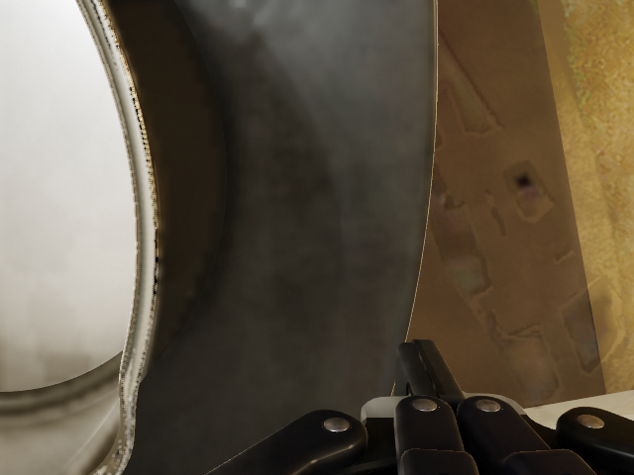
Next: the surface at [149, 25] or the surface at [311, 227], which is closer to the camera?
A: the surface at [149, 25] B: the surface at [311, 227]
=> A
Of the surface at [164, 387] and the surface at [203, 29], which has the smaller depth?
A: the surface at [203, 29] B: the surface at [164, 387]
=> A
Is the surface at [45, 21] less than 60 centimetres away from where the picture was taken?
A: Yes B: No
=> A
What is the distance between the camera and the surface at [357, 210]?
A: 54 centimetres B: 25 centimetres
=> B
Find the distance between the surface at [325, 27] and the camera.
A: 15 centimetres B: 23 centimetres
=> B
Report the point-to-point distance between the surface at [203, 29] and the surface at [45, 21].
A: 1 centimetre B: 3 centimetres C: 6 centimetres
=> C
